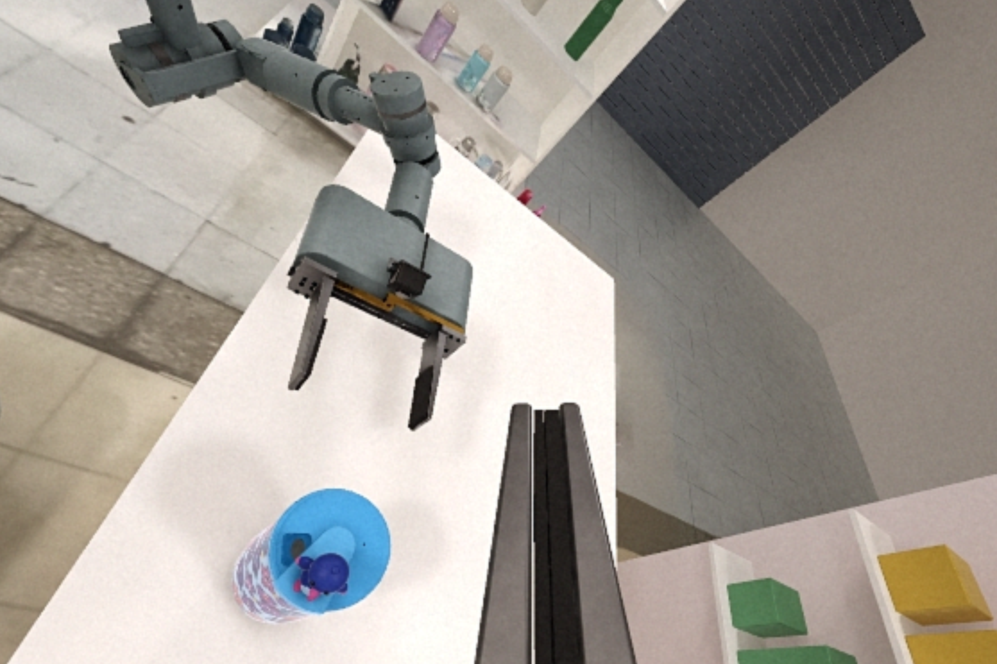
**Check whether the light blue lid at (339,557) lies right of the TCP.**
no

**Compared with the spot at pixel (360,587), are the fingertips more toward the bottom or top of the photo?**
top

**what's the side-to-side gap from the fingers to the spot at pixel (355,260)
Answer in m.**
left by 0.148 m

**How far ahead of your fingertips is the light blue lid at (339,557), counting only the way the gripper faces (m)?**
approximately 0.090 m

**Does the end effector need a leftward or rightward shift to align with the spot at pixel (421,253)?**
left

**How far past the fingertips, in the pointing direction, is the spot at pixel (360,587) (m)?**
approximately 0.102 m

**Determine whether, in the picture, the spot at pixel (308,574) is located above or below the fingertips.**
below

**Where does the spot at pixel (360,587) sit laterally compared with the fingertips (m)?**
left by 0.117 m

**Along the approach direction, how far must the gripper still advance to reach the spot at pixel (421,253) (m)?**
approximately 0.358 m

